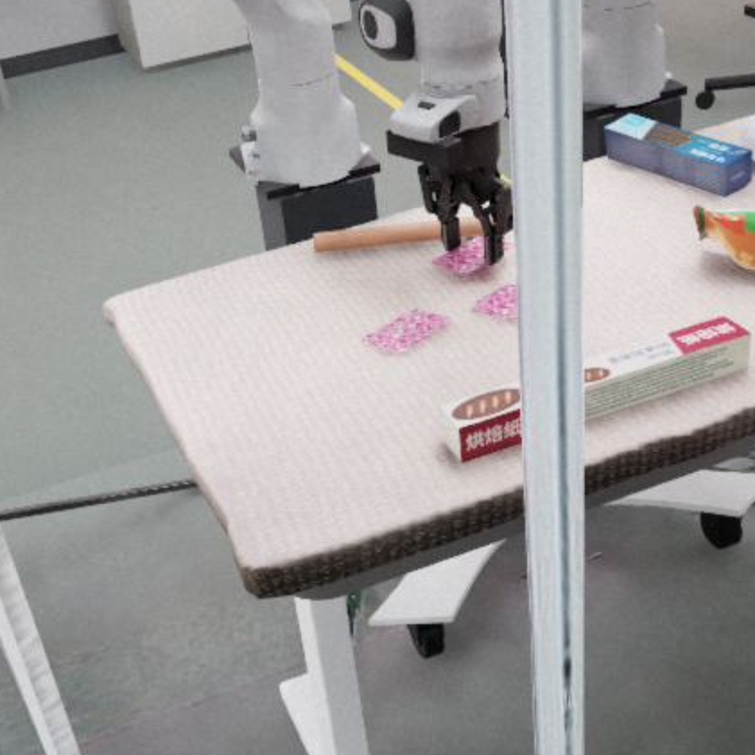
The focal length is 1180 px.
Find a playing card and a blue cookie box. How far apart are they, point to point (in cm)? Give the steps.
Playing card: at (474, 251), depth ≈ 139.4 cm
Blue cookie box: at (682, 155), depth ≈ 148.8 cm
Gap in the image plane ≈ 30.6 cm
Depth gap = 148.8 − 139.4 = 9.4 cm
Distance = √(gap in the image plane² + depth gap²) = √(30.6² + 9.4²) = 32.0 cm
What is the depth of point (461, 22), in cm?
119.7
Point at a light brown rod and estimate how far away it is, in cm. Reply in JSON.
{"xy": [370, 237], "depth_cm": 145.8}
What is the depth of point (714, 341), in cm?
111.3
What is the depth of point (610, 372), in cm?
109.3
